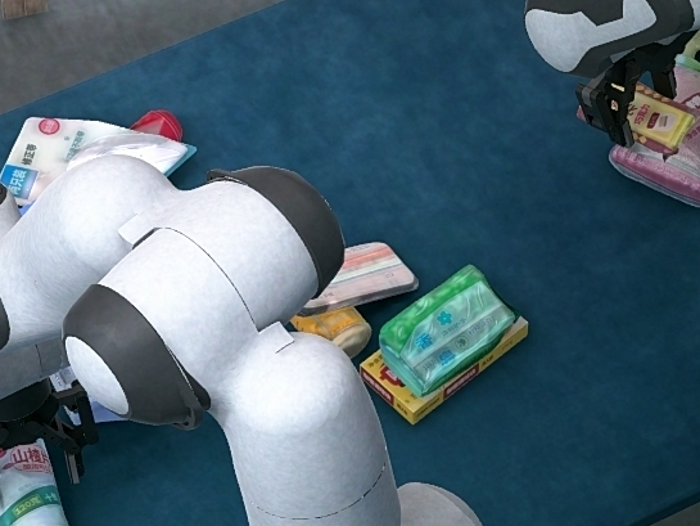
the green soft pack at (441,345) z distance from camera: 276cm
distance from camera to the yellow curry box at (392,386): 278cm
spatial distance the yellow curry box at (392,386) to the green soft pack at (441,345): 6cm
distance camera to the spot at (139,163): 213cm
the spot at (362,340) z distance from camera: 282cm
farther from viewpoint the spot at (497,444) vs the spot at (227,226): The spot at (497,444)
